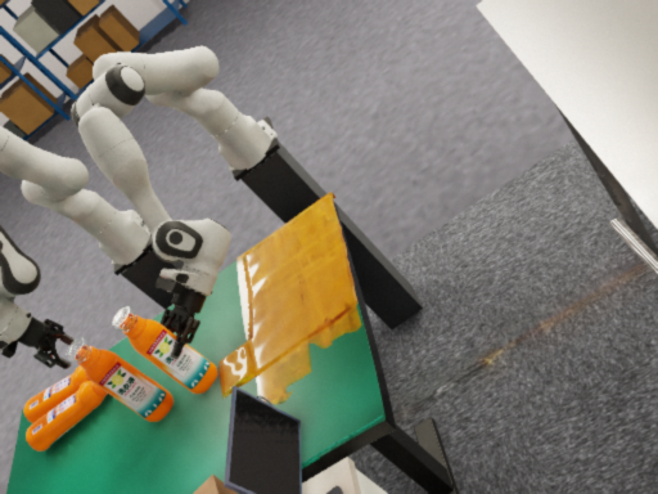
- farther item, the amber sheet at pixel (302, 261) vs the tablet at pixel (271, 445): the amber sheet
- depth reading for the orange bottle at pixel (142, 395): 1.9 m
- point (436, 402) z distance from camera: 2.6 m
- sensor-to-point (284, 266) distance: 2.1 m
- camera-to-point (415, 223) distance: 3.2 m
